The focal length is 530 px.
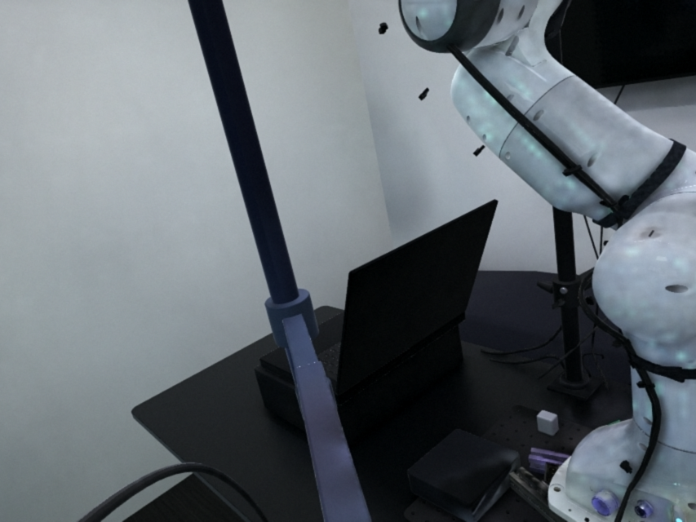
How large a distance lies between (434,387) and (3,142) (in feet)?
4.549

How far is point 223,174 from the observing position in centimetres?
201.0

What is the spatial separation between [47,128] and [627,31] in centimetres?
174.0

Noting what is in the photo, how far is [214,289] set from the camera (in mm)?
2031

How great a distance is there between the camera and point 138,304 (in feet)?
6.001

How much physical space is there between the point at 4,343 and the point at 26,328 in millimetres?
72

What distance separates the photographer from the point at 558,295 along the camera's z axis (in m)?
0.898

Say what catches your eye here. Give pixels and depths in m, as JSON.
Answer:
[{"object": "notebook computer", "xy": [383, 320], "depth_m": 0.857}, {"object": "mini computer", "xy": [471, 481], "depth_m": 0.732}]

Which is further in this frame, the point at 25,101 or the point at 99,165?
the point at 99,165

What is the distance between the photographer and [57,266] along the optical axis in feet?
5.372

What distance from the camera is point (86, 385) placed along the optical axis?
1.733m

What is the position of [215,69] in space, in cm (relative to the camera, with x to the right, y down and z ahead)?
(-11.2, -16.2, 44.6)

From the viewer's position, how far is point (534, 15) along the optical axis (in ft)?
1.773

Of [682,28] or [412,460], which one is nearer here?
[412,460]

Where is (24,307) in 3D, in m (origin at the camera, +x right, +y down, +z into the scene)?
(-0.985, 0.141, 1.585)

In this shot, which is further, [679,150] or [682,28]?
[682,28]

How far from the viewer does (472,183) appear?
2.253 meters

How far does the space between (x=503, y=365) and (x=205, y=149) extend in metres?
1.361
